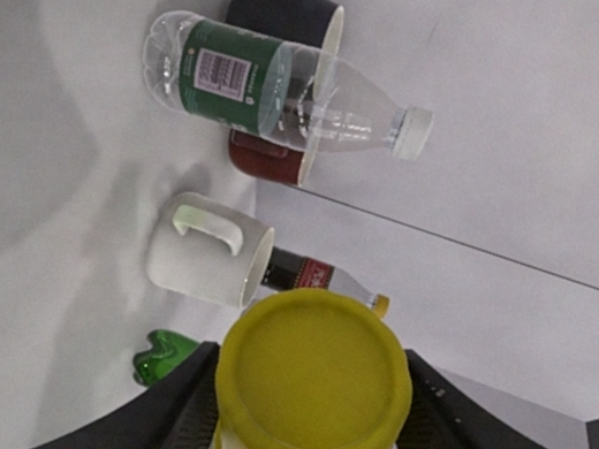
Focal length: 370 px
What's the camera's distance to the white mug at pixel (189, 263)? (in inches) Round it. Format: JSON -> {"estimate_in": 12}
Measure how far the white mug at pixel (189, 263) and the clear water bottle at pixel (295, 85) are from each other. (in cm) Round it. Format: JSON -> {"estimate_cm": 17}
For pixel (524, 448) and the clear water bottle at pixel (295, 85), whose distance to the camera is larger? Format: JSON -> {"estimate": "clear water bottle at pixel (295, 85)"}
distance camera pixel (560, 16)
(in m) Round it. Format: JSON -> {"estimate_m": 0.33}
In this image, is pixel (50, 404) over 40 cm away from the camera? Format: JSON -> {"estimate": false}
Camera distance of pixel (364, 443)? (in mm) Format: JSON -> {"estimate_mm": 79}
